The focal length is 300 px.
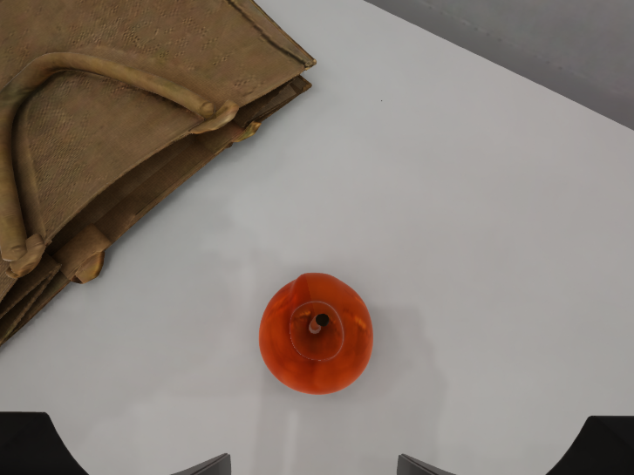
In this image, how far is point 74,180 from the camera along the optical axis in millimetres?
232

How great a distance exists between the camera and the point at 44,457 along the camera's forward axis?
0.046 m

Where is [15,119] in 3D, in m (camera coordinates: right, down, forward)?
(-0.254, -0.099, 0.261)

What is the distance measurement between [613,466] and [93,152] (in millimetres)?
309

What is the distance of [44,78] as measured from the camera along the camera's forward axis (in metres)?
0.265

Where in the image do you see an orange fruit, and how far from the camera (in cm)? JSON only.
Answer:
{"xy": [304, 318], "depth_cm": 17.2}

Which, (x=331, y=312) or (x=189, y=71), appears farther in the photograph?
(x=189, y=71)

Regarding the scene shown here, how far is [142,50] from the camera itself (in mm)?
278

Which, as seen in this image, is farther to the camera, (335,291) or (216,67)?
(216,67)

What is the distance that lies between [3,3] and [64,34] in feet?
0.229

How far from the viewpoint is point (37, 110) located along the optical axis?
26.3 cm

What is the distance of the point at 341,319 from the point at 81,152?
23.9 centimetres

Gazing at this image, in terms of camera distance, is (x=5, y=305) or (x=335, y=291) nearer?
(x=335, y=291)

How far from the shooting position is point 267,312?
209 millimetres

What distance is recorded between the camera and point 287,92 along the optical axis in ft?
1.053

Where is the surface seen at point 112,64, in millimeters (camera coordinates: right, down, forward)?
(-168, -141, 253)

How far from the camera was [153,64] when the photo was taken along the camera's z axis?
0.274 meters

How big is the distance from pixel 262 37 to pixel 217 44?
0.142ft
